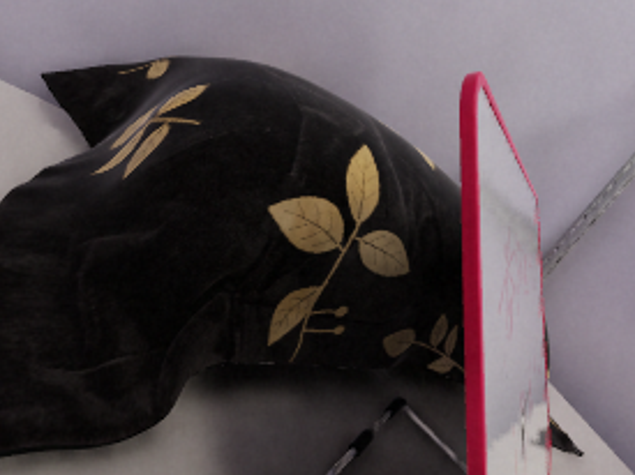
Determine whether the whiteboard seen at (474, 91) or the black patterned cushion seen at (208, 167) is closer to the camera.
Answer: the whiteboard
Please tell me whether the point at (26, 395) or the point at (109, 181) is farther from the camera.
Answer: the point at (109, 181)
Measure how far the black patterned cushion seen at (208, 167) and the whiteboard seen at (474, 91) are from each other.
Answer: 18.8 centimeters
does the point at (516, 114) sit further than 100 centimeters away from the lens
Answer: nope
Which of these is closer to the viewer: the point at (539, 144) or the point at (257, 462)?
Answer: the point at (257, 462)
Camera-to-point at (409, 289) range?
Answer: 37.7 centimeters
